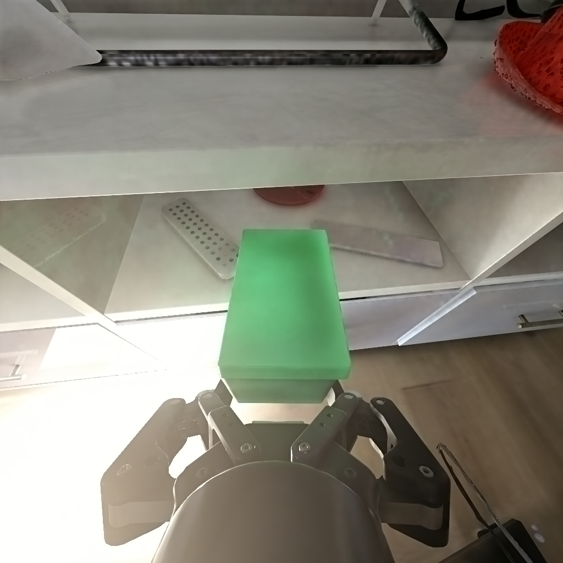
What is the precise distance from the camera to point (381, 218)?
0.406 meters

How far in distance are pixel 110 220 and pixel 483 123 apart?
423 millimetres

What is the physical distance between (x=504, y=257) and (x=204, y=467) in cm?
38.9

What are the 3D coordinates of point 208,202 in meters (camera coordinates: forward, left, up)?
(0.420, 0.137, 0.148)

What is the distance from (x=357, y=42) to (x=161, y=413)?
1.506 ft

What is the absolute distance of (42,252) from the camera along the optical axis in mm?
216

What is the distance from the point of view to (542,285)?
14.24 inches

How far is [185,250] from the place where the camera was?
0.353 m

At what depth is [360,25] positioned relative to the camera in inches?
14.25

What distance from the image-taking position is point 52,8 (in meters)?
0.380

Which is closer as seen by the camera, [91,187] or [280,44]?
[91,187]

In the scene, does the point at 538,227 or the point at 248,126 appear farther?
the point at 538,227

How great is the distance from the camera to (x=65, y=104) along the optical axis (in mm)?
169

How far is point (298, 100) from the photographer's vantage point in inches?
7.23

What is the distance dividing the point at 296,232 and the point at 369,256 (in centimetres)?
18.6

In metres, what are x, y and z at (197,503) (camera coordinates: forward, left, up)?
(0.064, 0.024, -0.063)

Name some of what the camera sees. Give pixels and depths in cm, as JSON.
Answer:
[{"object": "flat rectangular slab", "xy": [340, 232], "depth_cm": 37.1}, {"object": "green box", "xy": [296, 303], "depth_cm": 16.4}]
